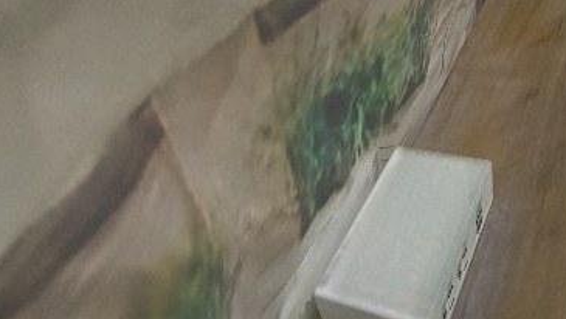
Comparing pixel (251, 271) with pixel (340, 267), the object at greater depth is pixel (340, 267).
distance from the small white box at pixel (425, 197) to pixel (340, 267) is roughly 7.5 cm
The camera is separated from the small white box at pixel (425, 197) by 36.2 cm.
